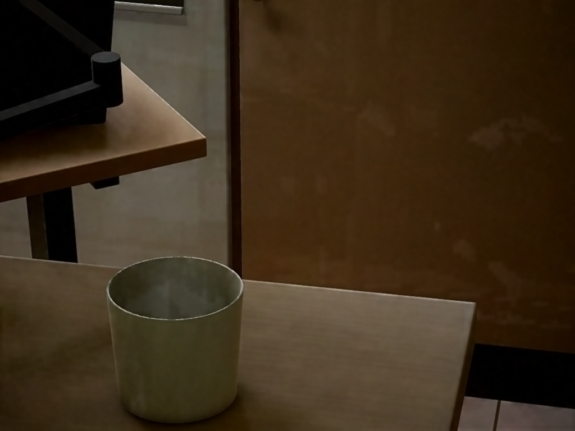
pixel (236, 255) distance from the cylindrical container @ (175, 371): 1.75 metres
depth to the cylindrical container @ (175, 371): 1.46 metres
estimated 3D distance, pixel (169, 103) to pixel (316, 87): 0.28 metres
viewer distance to pixel (169, 103): 3.07 metres
